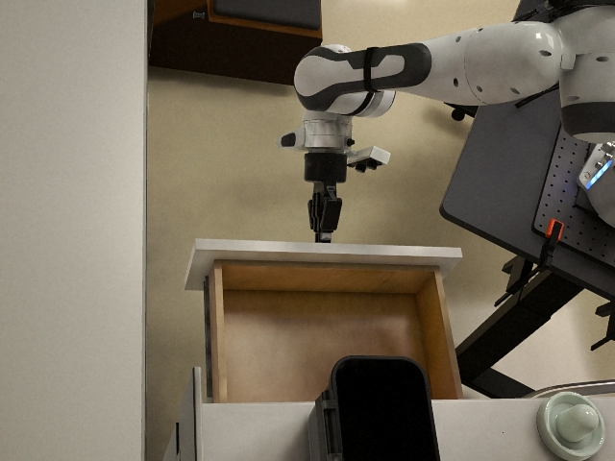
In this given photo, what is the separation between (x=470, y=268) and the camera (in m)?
2.387

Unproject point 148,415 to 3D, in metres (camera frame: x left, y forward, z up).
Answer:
(0.383, 1.949, -0.445)

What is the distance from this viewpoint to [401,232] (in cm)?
239.0

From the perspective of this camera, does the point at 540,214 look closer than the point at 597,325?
Yes

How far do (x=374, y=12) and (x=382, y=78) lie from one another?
1.742m

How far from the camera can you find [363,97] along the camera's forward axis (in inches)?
50.94

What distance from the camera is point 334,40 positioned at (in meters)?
2.712

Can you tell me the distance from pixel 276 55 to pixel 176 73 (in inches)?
12.90

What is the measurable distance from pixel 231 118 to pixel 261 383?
1284mm

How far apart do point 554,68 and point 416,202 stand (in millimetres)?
1401

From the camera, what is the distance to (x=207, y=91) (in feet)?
8.124

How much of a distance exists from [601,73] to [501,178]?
19.41 inches

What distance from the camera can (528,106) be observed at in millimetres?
1648

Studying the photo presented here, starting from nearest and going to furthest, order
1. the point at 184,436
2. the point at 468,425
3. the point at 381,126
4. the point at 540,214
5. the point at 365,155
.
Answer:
the point at 184,436 → the point at 468,425 → the point at 365,155 → the point at 540,214 → the point at 381,126

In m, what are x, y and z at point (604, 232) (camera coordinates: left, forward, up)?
(-0.556, 1.513, -0.004)

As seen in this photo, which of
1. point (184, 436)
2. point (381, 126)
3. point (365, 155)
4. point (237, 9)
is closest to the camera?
point (184, 436)

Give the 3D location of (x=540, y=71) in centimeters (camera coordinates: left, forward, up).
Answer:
(-30.4, 105.6, 20.8)

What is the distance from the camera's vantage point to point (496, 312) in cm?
187.9

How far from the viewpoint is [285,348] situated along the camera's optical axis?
135.8 cm

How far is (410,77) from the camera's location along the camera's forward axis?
3.764 feet

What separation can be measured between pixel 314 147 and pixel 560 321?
1295 mm

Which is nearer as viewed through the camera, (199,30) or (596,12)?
(596,12)

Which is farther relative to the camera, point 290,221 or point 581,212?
point 290,221
